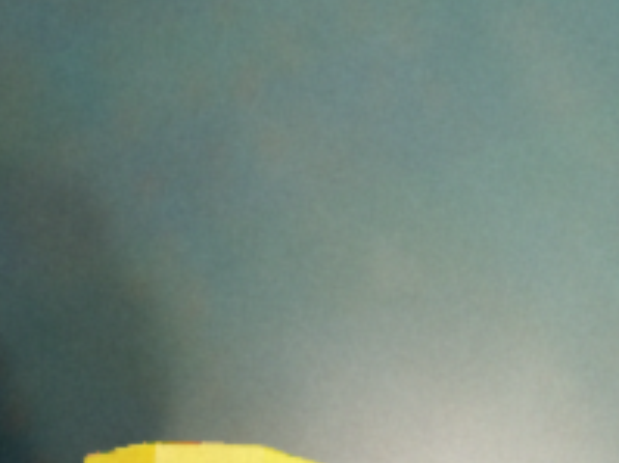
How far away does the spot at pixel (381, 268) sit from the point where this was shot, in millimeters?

151 mm

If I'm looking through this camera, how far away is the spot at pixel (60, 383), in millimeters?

135 mm

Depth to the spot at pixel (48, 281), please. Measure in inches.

5.3 in

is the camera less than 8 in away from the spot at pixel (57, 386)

yes

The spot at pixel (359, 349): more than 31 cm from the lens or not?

no

